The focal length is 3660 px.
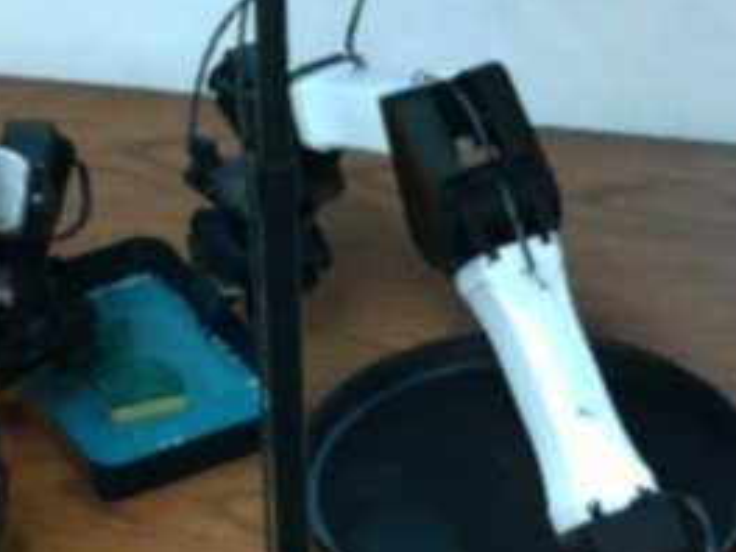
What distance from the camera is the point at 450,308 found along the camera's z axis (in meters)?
2.975

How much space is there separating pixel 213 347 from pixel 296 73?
30.5cm

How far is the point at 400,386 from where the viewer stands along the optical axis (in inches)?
113.46

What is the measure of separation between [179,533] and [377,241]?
0.412 m

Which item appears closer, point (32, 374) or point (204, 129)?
point (32, 374)

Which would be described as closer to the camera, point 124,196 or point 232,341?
point 232,341

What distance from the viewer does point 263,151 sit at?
231.1 cm

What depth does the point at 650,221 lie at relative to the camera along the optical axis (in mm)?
3073

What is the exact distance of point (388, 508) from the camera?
2.758 m

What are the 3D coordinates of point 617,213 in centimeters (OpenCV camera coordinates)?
(21.0, -5.3, 308.4)

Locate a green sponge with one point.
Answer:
(146,391)

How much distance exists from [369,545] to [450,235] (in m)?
0.338

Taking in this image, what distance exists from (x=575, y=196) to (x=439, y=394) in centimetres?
30.6

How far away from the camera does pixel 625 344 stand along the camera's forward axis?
2.890m

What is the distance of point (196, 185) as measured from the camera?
2.873m

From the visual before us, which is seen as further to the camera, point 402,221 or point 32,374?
point 402,221

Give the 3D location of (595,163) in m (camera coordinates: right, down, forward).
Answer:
(0.195, -0.097, 3.147)

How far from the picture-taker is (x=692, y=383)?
2851mm
